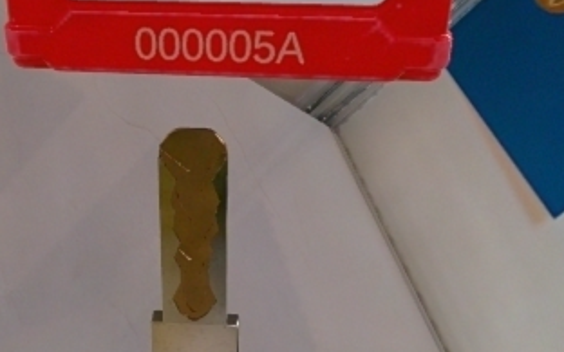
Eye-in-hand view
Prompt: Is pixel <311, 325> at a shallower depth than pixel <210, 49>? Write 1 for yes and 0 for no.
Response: 0

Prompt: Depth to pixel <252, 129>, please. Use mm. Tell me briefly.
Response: About 740 mm from the camera.

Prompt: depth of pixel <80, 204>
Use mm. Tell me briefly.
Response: Close to 468 mm.

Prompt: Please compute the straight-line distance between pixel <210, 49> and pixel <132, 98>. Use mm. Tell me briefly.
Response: 553 mm

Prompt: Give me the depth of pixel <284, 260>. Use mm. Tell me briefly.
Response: Somewhere near 612 mm.

